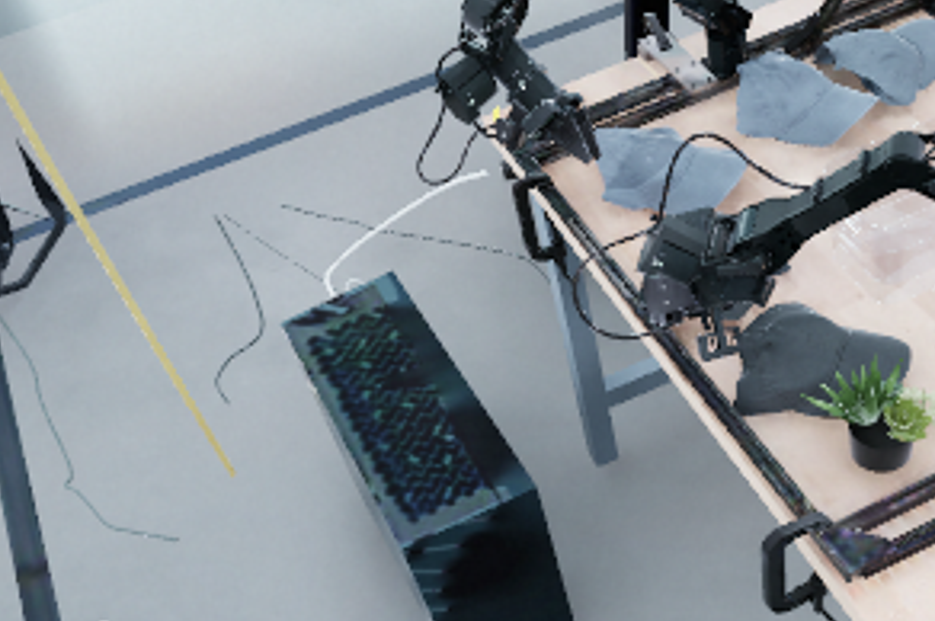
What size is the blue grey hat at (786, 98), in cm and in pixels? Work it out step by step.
Real size ≈ 20.3 cm
Endpoints: (736, 90), (865, 111)
Size in pixels = √((865 − 736)² + (111 − 90)²) = 131 px
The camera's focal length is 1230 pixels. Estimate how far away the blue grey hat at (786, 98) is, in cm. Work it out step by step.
Depth = focal length × real size / size in pixels = 1230 × 20.3 / 131 = 190.6 cm
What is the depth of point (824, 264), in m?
1.69
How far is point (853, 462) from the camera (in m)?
1.46
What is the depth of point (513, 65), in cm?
167.3
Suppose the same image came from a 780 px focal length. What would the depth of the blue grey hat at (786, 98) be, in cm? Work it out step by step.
Depth = focal length × real size / size in pixels = 780 × 20.3 / 131 = 120.9 cm
